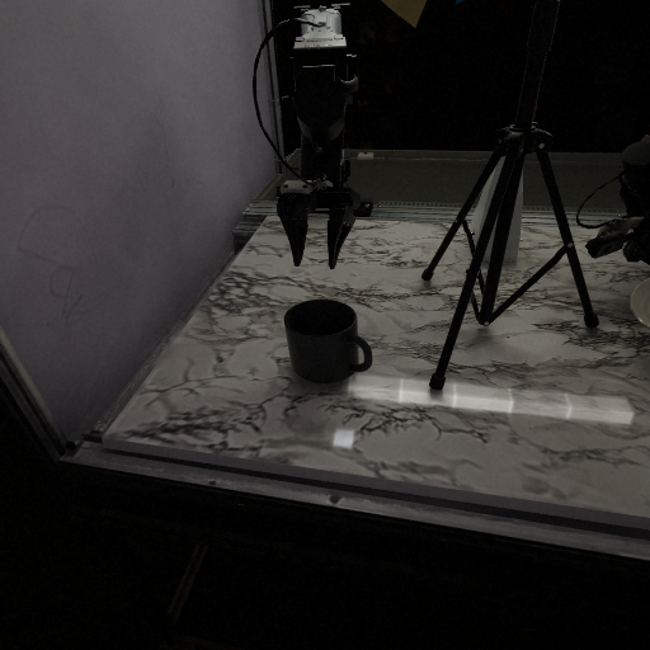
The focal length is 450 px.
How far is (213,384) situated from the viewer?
25.10 inches

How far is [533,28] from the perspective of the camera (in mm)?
475

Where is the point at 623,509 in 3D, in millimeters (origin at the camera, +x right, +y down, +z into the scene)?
(304, 188, 460)

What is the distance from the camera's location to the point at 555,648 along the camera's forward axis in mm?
1006

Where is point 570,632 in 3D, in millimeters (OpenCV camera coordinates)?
(559, 700, 1028)

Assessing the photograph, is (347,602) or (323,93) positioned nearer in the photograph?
(323,93)

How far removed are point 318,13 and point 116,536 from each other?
863 mm

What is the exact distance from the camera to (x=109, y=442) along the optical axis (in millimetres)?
569

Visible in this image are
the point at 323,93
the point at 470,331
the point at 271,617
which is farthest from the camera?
the point at 271,617

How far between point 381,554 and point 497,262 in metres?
0.41

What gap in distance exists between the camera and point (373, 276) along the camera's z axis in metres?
0.86

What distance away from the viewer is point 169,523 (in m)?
0.59

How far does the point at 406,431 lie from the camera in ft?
1.82

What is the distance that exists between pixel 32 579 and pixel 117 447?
3.078 feet

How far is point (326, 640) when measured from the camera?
1037 millimetres

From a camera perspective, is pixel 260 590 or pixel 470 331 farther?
pixel 260 590

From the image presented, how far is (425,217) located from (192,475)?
0.79 m
